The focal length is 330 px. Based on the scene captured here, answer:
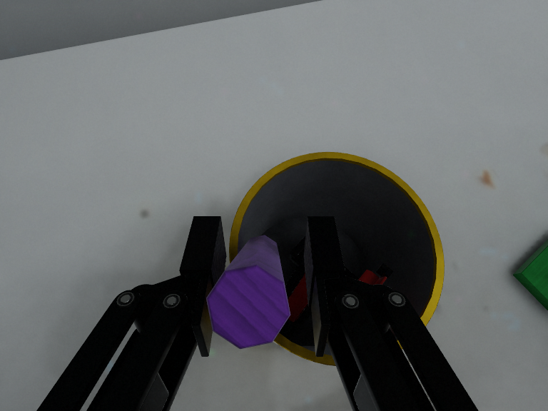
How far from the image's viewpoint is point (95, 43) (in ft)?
0.797

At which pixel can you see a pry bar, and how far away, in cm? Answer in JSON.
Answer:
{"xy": [248, 307], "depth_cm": 5.8}

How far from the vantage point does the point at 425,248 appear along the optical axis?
12.5 cm

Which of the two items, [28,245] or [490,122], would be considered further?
[490,122]

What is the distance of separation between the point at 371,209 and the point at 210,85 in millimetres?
149

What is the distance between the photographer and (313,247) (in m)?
0.087

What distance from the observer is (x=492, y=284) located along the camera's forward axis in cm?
19.8

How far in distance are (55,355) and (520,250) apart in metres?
0.271

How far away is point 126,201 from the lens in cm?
20.2

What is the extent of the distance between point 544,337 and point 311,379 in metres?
0.135

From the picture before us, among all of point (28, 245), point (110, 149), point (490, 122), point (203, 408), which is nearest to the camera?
point (203, 408)

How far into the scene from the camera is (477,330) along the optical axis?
18.8 cm

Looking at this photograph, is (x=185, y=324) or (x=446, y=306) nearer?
(x=185, y=324)

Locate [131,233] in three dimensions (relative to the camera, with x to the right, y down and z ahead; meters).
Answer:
(-0.083, 0.017, 0.196)

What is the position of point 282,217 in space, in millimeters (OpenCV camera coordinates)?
(5, 7, 187)

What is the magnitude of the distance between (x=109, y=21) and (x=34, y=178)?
0.126 metres

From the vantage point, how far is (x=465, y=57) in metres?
0.260

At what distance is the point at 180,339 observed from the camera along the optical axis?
0.084 metres
